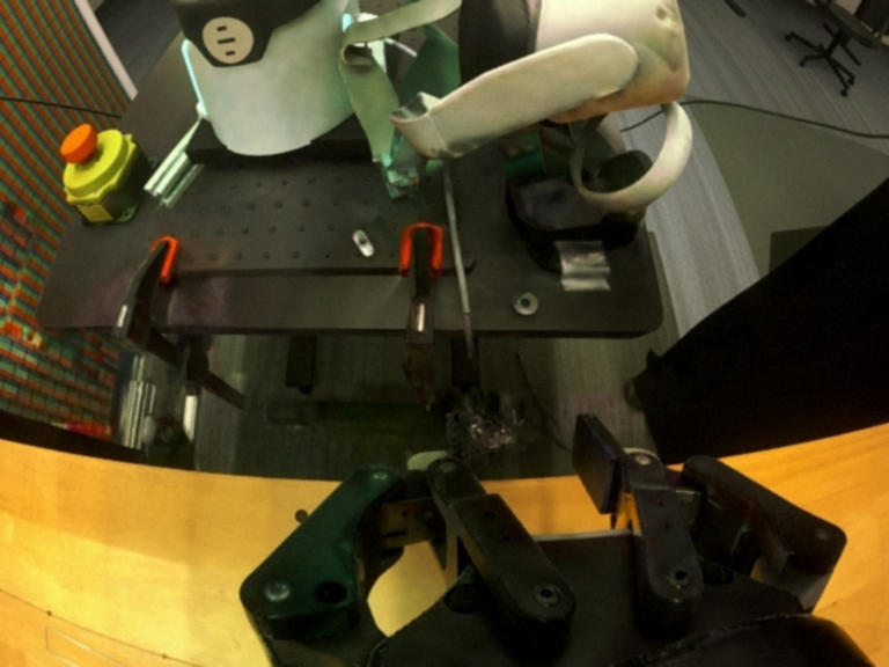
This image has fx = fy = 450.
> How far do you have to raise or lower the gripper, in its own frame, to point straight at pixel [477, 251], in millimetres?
62 mm up
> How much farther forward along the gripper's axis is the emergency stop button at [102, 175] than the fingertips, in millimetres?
193 mm
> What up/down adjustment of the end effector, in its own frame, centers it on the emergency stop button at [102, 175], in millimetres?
151 mm up
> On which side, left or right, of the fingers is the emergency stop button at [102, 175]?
left
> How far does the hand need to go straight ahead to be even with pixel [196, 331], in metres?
0.176 m
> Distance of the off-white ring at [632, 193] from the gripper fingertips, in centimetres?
16.6 cm
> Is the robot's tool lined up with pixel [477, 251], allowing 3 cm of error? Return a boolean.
false
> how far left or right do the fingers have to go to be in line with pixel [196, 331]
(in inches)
9.2 in left
